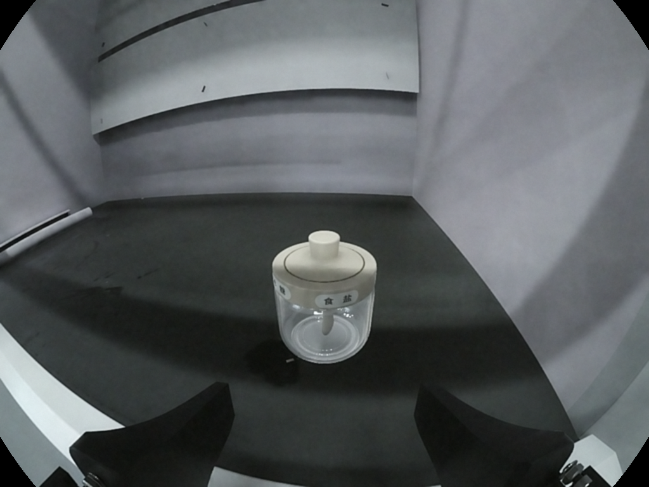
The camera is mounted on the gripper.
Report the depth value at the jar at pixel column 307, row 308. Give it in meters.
0.17

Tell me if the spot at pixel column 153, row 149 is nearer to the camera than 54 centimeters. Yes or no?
no

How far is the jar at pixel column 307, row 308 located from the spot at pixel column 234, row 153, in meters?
0.71

